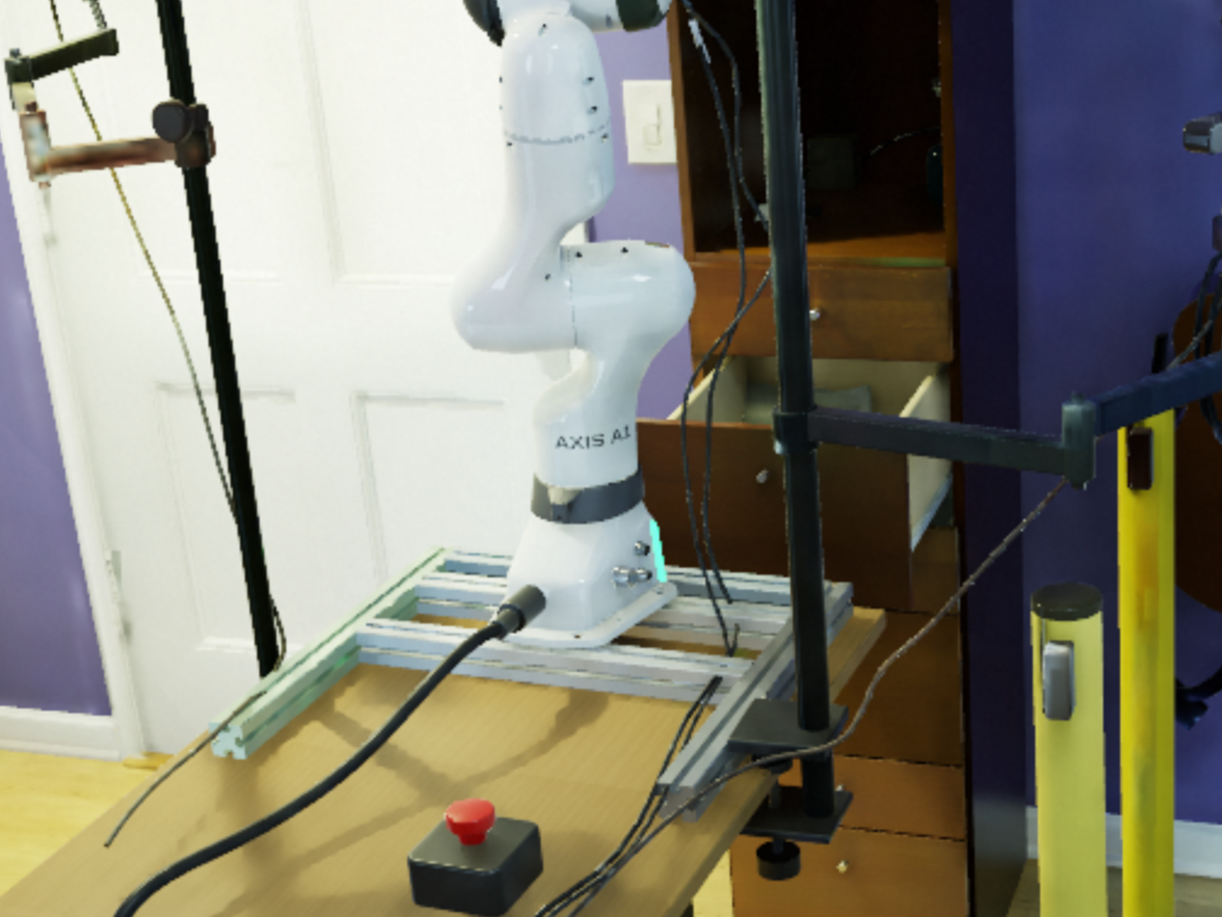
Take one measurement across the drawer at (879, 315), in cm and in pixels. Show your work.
Physical span ≈ 12.5 cm
Edges: (878, 361), (881, 267)
Span in the image = √((881 - 878)² + (361 - 267)²) = 94 px
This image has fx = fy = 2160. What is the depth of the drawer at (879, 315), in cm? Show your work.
Distance from the camera = focal length · physical span / span in the image = 2160 · 12.5 / 94 = 287.2 cm
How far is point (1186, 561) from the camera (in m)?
3.021
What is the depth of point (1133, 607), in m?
2.497
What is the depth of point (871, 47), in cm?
303.8
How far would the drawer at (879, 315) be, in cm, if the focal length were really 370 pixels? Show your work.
Distance from the camera = focal length · physical span / span in the image = 370 · 12.5 / 94 = 49.2 cm
